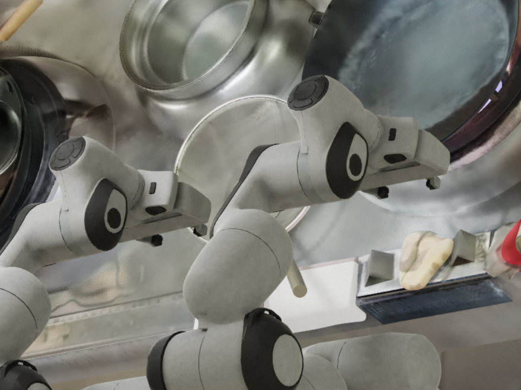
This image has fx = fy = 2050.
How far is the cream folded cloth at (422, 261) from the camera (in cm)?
348.5
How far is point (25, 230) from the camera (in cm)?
316.3
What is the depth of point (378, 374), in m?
2.879
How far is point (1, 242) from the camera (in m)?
3.924
